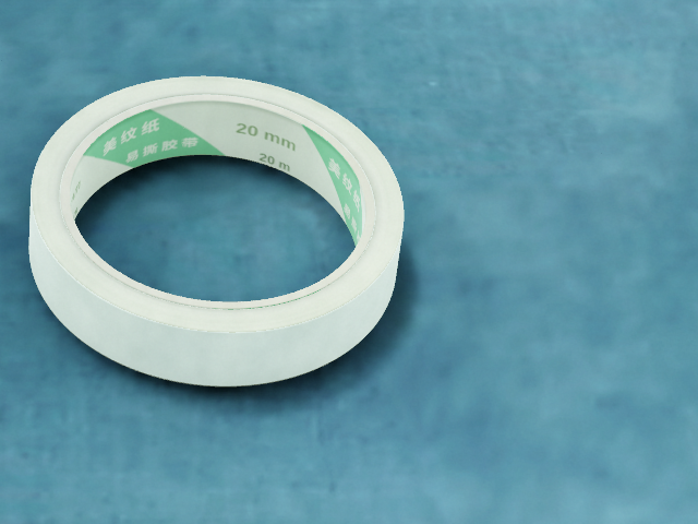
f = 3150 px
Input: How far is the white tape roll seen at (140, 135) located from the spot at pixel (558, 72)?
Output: As the crow flies, the white tape roll seen at (140, 135) to the spot at pixel (558, 72) is 0.130 m.
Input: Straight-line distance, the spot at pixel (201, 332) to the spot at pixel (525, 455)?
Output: The distance separating the spot at pixel (201, 332) and the spot at pixel (525, 455) is roughly 0.087 m.
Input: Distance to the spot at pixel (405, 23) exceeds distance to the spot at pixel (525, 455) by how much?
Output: In this image, the spot at pixel (405, 23) is behind the spot at pixel (525, 455) by roughly 0.120 m.
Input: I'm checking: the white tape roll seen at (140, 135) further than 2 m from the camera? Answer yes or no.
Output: No.
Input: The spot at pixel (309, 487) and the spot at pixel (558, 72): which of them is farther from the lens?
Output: Of the spot at pixel (309, 487) and the spot at pixel (558, 72), the more remote from the camera is the spot at pixel (558, 72).
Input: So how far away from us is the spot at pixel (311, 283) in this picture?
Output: From where the picture was taken, the spot at pixel (311, 283) is about 0.831 m away.
